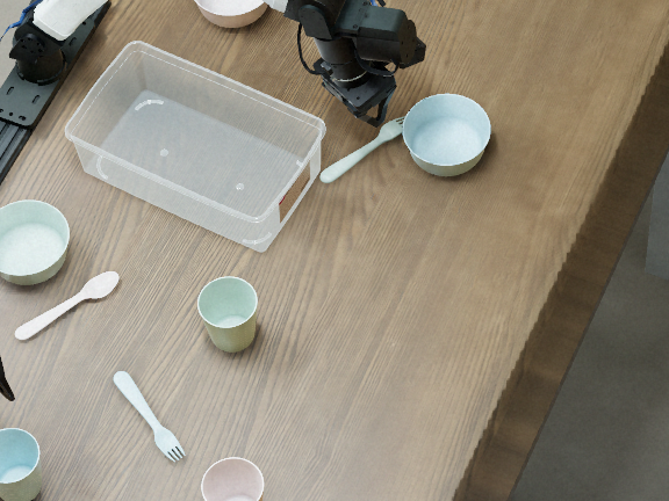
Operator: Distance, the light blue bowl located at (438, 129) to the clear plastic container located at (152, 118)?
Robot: roughly 0.39 m
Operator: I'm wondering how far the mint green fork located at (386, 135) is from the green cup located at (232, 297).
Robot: roughly 0.34 m
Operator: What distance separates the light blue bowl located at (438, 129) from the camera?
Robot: roughly 3.18 m
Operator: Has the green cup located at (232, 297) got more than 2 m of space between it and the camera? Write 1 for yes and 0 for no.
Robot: 1
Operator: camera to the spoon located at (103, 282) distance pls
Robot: roughly 3.08 m
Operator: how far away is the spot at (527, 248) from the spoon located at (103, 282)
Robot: roughly 0.56 m
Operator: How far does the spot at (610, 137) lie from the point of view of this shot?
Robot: roughly 3.16 m
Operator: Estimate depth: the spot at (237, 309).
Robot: roughly 3.03 m
